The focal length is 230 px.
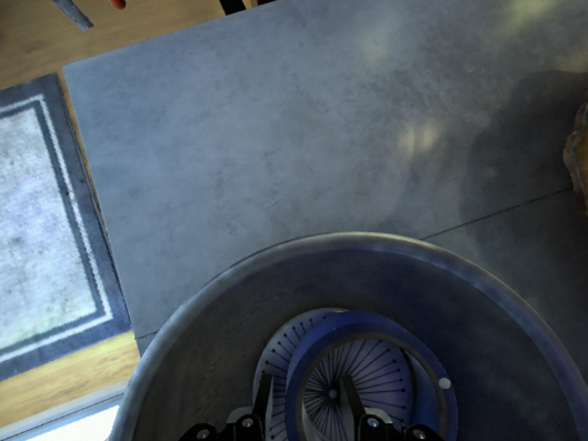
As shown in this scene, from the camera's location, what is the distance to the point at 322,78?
0.182 m

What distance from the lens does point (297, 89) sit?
0.594 feet

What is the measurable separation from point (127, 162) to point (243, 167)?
0.090 meters

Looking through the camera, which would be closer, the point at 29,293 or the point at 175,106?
the point at 175,106

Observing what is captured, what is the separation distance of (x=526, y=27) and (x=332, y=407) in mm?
326

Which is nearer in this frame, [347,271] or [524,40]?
[347,271]

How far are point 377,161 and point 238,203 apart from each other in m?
0.112

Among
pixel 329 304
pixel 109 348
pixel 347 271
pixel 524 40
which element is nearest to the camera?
pixel 347 271

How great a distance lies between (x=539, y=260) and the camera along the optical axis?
0.167 meters

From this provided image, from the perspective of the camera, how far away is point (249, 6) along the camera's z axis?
3.334ft

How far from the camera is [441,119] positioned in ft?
0.581

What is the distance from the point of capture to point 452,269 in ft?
0.307

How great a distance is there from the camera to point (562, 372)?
0.292ft

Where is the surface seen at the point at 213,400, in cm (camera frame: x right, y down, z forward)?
(-4.8, 10.8, 13.7)

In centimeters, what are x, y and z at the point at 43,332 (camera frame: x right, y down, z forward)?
(-96.8, 43.5, 90.1)

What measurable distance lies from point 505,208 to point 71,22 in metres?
1.659

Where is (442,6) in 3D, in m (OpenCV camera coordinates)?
(0.123, -0.177, 0.186)

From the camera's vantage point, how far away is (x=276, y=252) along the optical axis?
0.309ft

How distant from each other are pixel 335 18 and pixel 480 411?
28.9 centimetres

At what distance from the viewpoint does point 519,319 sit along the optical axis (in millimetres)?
92

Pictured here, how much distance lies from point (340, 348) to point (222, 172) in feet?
0.494

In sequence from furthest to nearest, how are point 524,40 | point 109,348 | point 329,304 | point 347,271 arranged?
point 109,348
point 524,40
point 329,304
point 347,271
